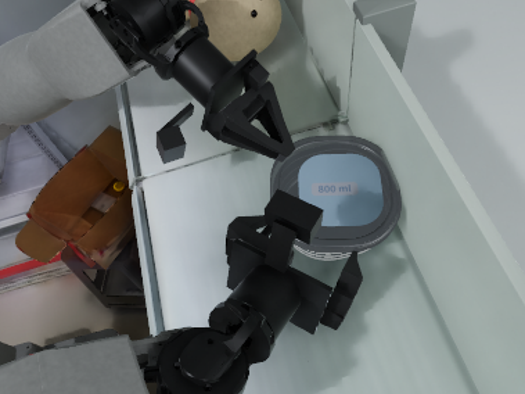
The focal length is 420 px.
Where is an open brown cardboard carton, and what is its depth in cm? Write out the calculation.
Pixel: (65, 214)
Opposite edges: (52, 176), (130, 238)
Span in pixels = sqrt((130 - 52)^2 + (238 - 176)^2) = 100 px
Actual span: about 34.3 cm
Distance = focal length * actual span / span in pixels = 420 * 34.3 / 100 = 144.1 cm
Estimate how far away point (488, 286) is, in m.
0.332
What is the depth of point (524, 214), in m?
0.482
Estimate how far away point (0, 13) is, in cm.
139.4
